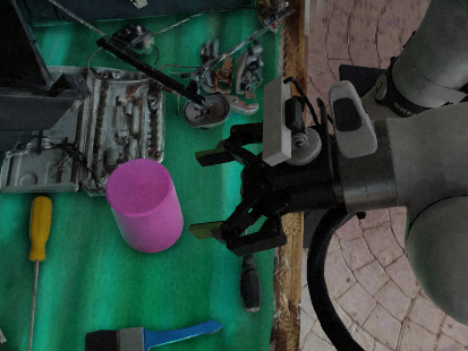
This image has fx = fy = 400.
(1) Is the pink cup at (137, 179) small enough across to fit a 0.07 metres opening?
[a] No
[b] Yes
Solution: [a] No
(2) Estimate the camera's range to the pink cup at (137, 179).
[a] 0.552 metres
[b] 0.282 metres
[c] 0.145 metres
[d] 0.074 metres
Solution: [a] 0.552 metres
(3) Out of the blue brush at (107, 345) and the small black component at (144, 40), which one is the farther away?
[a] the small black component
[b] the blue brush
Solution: [a] the small black component
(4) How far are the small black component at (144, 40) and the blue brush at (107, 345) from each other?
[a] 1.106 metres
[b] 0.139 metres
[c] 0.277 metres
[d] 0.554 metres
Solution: [d] 0.554 metres
